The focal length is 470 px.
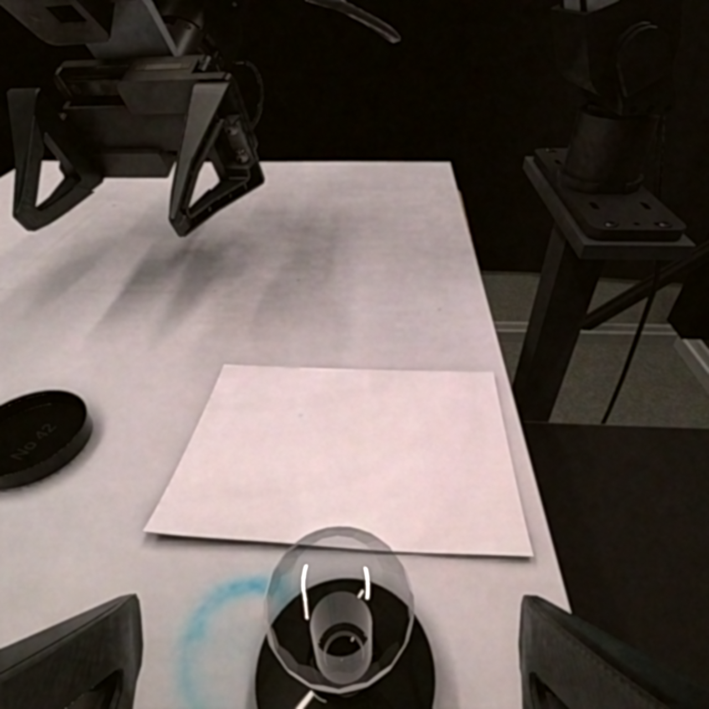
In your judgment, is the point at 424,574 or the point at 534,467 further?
the point at 534,467

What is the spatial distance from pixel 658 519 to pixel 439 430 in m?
0.280

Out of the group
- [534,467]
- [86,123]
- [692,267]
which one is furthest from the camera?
[692,267]

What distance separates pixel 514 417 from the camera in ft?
0.757

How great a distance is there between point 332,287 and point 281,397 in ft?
0.370

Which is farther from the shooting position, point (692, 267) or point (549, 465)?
point (692, 267)

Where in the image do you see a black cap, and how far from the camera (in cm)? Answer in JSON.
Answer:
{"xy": [34, 447], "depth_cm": 22.0}

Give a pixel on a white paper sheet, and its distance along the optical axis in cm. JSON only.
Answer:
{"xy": [313, 463], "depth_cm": 21.0}

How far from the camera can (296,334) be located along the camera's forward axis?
28.8 cm

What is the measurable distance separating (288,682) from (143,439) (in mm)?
136

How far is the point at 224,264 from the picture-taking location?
0.358 meters

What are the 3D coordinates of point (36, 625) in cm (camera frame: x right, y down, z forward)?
(-10.9, 9.3, 16.2)

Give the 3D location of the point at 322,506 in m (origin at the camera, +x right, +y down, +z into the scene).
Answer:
(-0.013, 0.062, 0.193)

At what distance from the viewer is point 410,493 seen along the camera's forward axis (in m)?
0.197

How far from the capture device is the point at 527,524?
0.613 ft

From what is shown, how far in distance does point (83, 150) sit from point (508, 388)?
1.013ft

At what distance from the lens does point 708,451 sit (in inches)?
17.13

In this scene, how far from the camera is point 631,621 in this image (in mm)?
325

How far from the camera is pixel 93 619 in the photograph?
74 mm
